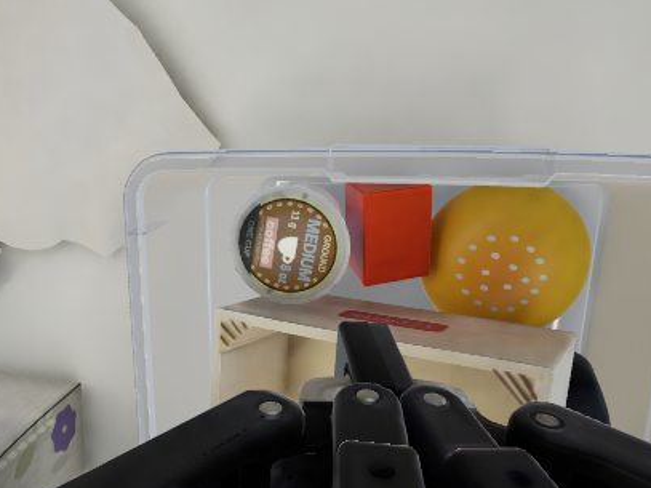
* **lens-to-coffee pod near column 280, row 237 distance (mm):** 278
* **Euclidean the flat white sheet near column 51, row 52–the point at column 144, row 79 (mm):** 42
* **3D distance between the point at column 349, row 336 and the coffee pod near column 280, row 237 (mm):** 128
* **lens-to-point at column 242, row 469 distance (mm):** 116
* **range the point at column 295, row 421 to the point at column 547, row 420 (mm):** 44
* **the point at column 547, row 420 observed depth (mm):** 120
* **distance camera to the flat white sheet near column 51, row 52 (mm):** 294
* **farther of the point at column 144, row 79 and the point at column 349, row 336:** point at column 144, row 79
